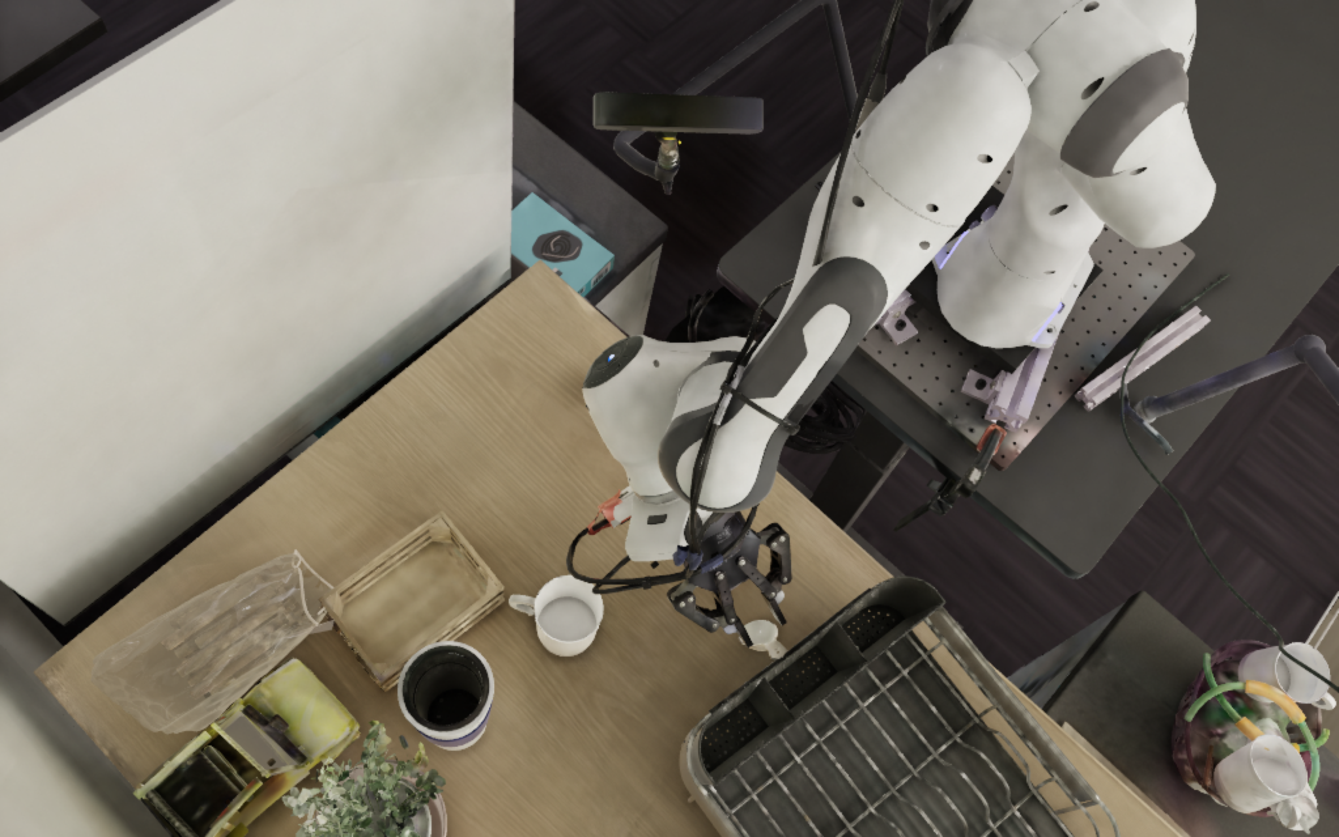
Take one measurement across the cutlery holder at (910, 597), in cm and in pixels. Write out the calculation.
Actual size: about 6.4 cm
Opposite edges: (789, 649), (827, 697)
Size in pixels = sqrt((827 - 789)^2 + (697 - 649)^2) = 61 px
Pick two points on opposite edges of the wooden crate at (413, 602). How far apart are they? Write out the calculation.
Actual size: about 16.2 cm
Opposite edges: (350, 647), (475, 551)
Size in pixels = sqrt((475 - 350)^2 + (647 - 551)^2) = 158 px
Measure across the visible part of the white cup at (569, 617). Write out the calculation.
Actual size: about 8.0 cm
Opposite edges: (544, 585), (590, 643)
Size in pixels = sqrt((590 - 544)^2 + (643 - 585)^2) = 74 px
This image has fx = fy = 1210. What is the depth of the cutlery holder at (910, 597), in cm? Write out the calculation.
Depth = focal length * actual size / size in pixels = 1210 * 6.4 / 61 = 127.0 cm
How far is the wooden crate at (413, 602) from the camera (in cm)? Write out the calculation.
Depth = focal length * actual size / size in pixels = 1210 * 16.2 / 158 = 124.1 cm
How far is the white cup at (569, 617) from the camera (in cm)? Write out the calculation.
Depth = focal length * actual size / size in pixels = 1210 * 8.0 / 74 = 130.8 cm
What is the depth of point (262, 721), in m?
1.192
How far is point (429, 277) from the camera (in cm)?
149.3
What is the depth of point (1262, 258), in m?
1.699
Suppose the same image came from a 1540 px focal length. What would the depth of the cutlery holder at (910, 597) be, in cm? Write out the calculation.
Depth = focal length * actual size / size in pixels = 1540 * 6.4 / 61 = 161.6 cm
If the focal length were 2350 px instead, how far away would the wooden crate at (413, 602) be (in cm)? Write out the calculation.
Depth = focal length * actual size / size in pixels = 2350 * 16.2 / 158 = 240.9 cm
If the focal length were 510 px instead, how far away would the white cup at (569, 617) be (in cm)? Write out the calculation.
Depth = focal length * actual size / size in pixels = 510 * 8.0 / 74 = 55.1 cm
